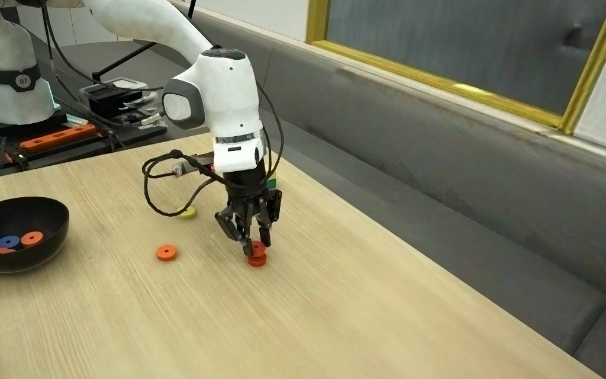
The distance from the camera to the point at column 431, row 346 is 67.9 cm.
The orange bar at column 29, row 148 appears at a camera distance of 109.4 cm.
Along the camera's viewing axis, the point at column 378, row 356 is 65.4 cm out.
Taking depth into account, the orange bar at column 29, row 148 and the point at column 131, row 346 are 72.1 cm apart.
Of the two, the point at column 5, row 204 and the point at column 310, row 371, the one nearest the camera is the point at column 310, row 371.
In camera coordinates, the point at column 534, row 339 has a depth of 70.9 cm.
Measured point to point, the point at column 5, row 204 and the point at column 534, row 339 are 96.4 cm apart.
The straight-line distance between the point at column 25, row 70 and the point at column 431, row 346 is 113.7 cm.
